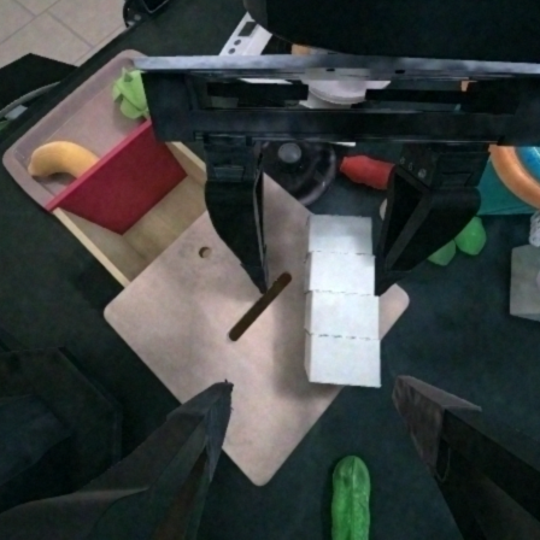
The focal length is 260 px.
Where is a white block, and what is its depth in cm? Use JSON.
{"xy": [318, 229], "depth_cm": 14.3}
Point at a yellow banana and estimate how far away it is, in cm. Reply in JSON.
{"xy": [51, 157], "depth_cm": 27.8}
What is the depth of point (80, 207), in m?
0.215
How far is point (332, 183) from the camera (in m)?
0.301
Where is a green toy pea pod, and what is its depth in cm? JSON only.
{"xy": [346, 504], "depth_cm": 21.7}
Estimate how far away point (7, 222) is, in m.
0.297
